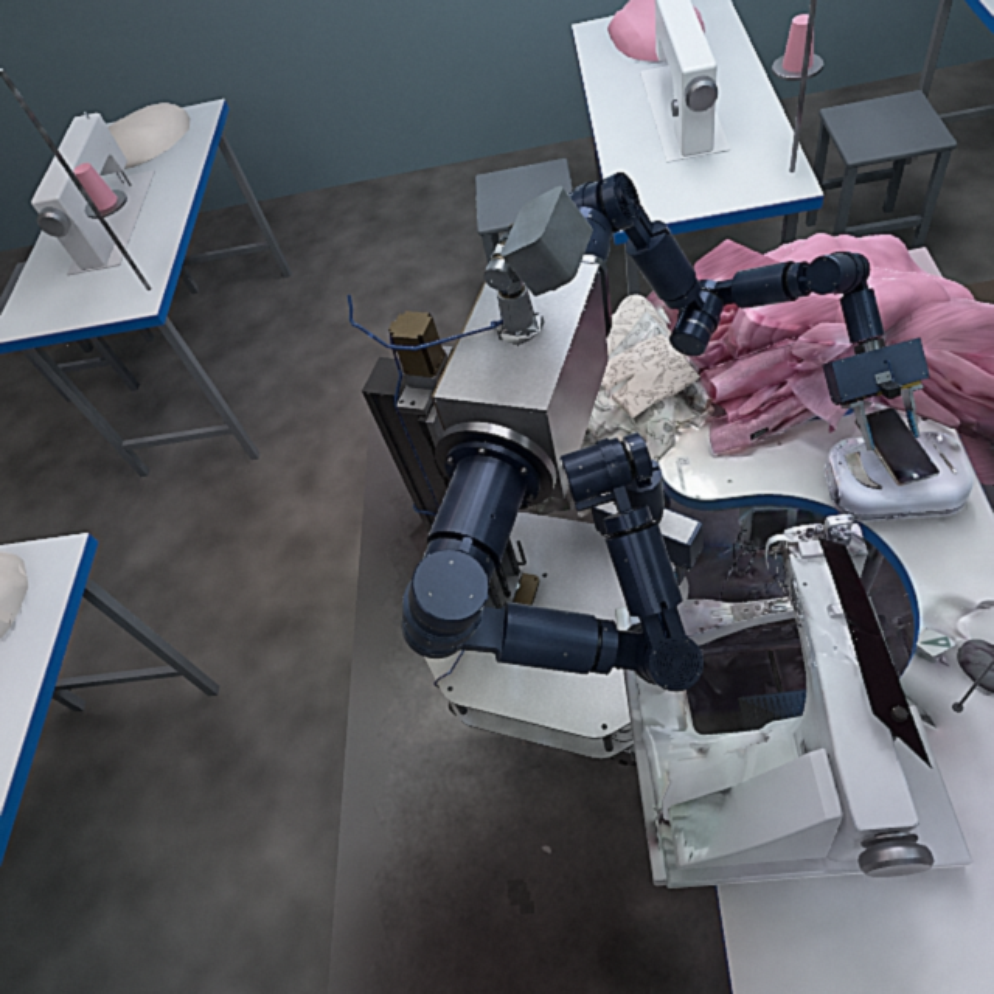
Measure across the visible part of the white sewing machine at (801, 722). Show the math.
Real size: about 42.6 cm
Edge pixels: (638, 778), (902, 689)
Size in the image = sqrt((902 - 638)^2 + (778 - 689)^2) = 279 px
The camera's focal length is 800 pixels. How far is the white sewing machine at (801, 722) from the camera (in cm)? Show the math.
Distance from the camera = focal length * real size / size in the image = 800 * 42.6 / 279 = 122.2 cm
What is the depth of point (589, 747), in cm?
184.4
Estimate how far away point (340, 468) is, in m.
2.834
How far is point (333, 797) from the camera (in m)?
2.154
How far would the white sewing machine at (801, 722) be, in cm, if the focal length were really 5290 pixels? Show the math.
Distance from the camera = focal length * real size / size in the image = 5290 * 42.6 / 279 = 807.7 cm
